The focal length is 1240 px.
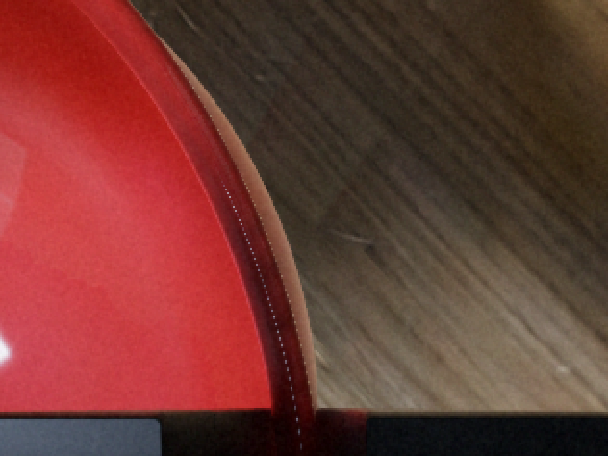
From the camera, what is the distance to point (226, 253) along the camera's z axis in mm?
223

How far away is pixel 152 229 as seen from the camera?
242 millimetres

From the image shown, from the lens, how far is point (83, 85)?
0.230 m

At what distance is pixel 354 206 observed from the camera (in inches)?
11.08

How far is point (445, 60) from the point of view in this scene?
0.785 feet

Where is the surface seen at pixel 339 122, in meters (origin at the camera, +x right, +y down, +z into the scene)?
(0.008, -0.023, 0.271)

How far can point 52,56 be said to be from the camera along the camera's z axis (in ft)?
0.748

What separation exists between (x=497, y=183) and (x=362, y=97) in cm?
3.6

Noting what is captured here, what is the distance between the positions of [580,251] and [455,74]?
0.042 meters

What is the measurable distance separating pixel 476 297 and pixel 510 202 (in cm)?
3.0

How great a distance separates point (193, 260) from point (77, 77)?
40 mm

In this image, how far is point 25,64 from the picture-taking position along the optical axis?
0.767ft

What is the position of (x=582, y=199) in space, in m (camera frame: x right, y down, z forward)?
(0.053, -0.005, 0.232)

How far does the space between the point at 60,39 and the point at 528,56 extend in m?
0.084

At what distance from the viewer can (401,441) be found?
0.389 ft

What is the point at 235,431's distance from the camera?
149mm

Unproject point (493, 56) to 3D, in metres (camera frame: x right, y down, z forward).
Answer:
(0.036, -0.032, 0.230)
